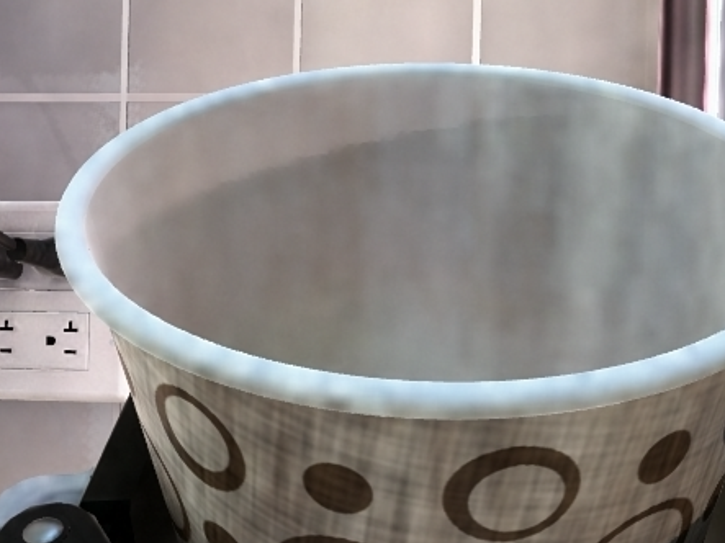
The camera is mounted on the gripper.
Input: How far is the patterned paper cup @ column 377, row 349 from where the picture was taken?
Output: Its depth is about 7.0 inches.
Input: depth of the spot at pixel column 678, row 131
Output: It's about 5.7 inches away.
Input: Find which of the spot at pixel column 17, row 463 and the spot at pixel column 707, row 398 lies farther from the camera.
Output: The spot at pixel column 17, row 463, I'd say.
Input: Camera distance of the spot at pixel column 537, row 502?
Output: Its depth is about 3.9 inches.
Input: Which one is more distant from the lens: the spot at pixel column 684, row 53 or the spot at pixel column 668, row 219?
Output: The spot at pixel column 684, row 53, I'd say.
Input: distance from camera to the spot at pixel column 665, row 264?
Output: It's about 6.0 inches away.
